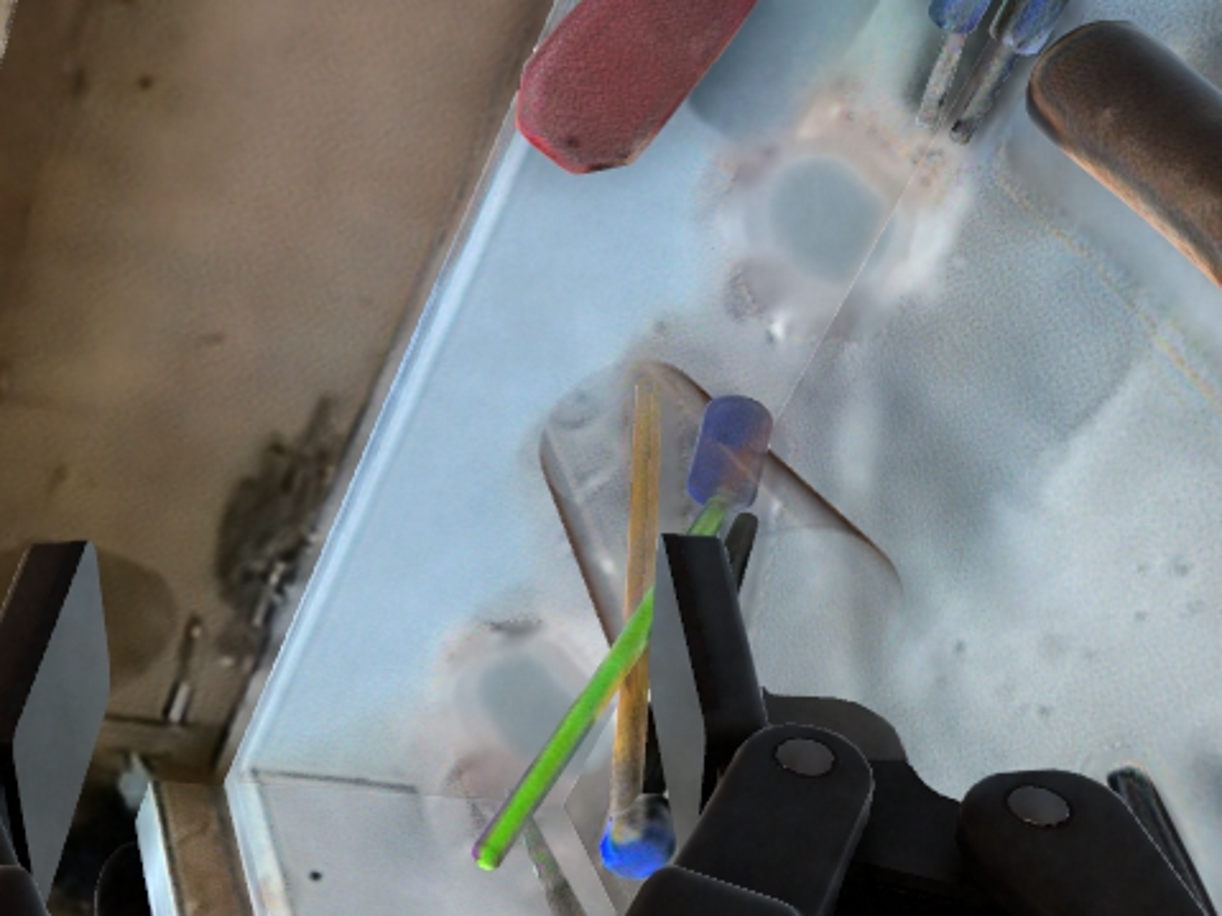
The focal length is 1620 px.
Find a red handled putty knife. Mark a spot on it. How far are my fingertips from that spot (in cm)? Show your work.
Where the fingertips would meet: at (379, 576), depth ≈ 19.0 cm
Red handled putty knife: at (600, 77), depth ≈ 36.6 cm
Ahead = object depth − fingertip depth = 36.6 − 19.0 = 17.6 cm
Right of the fingertips ≈ 4.2 cm
Down from the fingertips ≈ -10.0 cm
Distance = √(ahead² + right² + down²) = √(17.6² + 4.2² + (-10.0)²) = 20.7 cm
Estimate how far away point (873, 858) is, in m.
0.136
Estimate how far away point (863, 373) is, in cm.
43.2
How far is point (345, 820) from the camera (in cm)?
48.4
